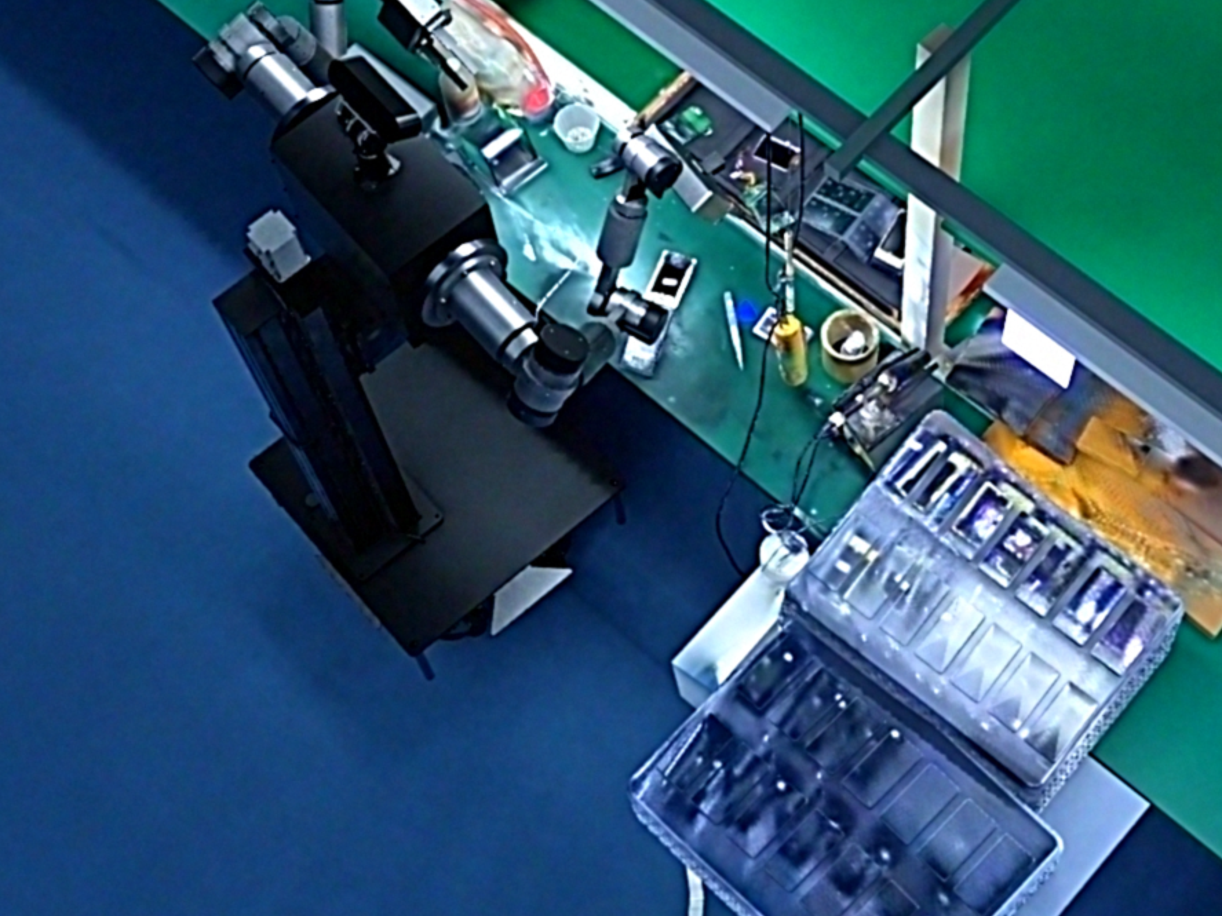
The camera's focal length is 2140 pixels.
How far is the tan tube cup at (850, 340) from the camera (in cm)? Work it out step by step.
Physical span ~ 12.2 cm
Edge pixels: (850, 308), (850, 382)
Span in pixels = 382 - 308 = 74 px
Distance = focal length * physical span / span in pixels = 2140 * 12.2 / 74 = 352.8 cm
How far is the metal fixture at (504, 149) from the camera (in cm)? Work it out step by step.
Physical span ~ 11.0 cm
Edge pixels: (478, 170), (526, 132)
Span in pixels = sqrt((526 - 478)**2 + (170 - 132)**2) = 61 px
Distance = focal length * physical span / span in pixels = 2140 * 11.0 / 61 = 385.9 cm
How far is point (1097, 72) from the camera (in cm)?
315.5
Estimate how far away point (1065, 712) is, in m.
3.03
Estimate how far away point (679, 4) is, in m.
2.73
